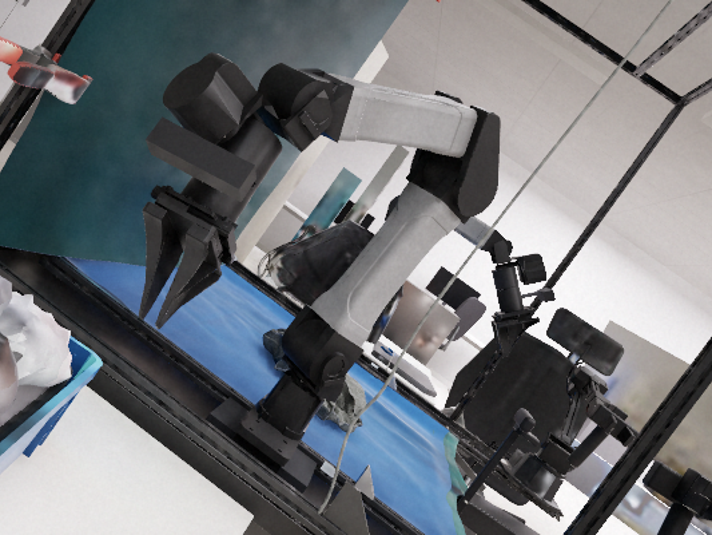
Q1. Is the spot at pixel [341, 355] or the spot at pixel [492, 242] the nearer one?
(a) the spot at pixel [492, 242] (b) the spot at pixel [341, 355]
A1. b

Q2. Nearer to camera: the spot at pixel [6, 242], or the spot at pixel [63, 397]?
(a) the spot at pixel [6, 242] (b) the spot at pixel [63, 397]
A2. b

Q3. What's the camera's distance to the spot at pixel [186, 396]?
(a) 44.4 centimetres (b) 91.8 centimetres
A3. b

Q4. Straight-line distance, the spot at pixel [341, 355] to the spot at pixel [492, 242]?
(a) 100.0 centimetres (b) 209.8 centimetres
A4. a

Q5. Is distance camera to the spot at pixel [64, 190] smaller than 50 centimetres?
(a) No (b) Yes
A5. a

